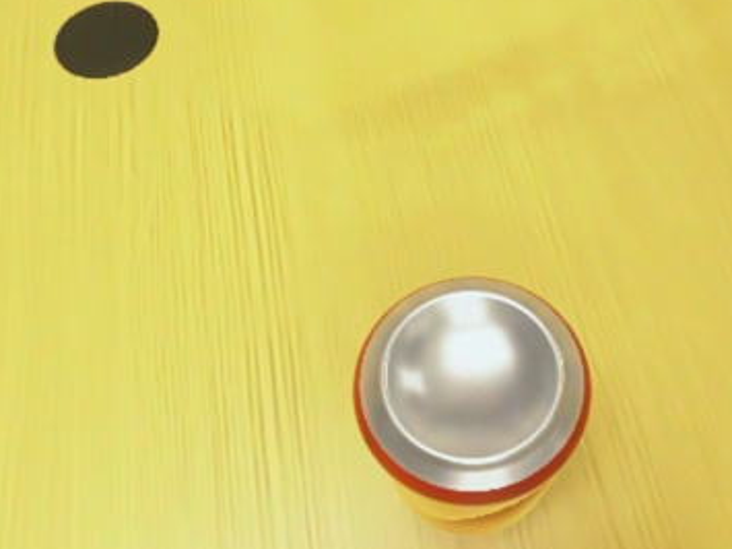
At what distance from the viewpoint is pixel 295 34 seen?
386 mm

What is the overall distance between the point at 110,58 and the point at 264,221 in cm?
14.5

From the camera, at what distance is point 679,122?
32.2cm

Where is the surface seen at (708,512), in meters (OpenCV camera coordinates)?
(0.144, 0.099, 0.228)

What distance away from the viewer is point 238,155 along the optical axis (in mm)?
349

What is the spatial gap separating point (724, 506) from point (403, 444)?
6.65 inches

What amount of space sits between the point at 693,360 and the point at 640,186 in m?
0.096

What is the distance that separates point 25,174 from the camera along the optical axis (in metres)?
0.361

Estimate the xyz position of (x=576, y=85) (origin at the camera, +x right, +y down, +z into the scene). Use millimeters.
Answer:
(120, -102, 343)

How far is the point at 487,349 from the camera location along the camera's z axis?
0.165 m

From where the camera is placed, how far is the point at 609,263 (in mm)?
289

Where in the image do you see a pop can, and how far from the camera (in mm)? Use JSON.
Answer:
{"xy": [495, 426], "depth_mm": 153}

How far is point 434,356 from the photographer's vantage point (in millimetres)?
166

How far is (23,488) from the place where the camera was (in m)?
0.278
